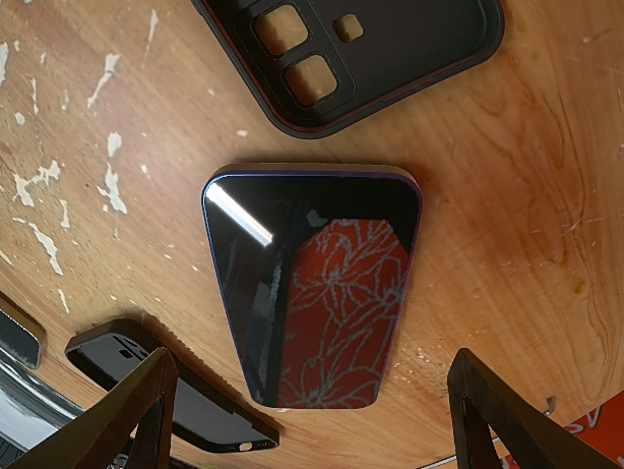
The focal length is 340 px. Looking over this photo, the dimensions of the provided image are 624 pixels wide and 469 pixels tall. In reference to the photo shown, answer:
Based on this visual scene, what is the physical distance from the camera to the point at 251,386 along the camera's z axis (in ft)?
0.550

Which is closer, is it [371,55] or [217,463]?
[371,55]

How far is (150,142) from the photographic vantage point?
105mm

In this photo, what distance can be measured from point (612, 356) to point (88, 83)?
1.204 ft

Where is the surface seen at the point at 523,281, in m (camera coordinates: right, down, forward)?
(0.099, 0.023, 0.136)

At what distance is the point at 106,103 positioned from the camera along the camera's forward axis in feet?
0.318

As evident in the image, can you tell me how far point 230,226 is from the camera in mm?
110

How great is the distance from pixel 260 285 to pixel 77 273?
0.098 m

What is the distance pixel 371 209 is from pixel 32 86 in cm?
13.7

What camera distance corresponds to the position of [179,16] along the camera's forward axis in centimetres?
8.3

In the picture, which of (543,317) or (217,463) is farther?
(217,463)

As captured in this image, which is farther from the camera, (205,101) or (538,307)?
(538,307)

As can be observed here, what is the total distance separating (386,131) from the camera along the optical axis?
0.335 ft

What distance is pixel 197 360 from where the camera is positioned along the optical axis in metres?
0.171

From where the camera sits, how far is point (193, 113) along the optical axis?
3.94 inches

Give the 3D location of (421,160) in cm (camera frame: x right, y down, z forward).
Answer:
(3.6, -2.5, 10.7)

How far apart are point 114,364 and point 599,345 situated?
327mm
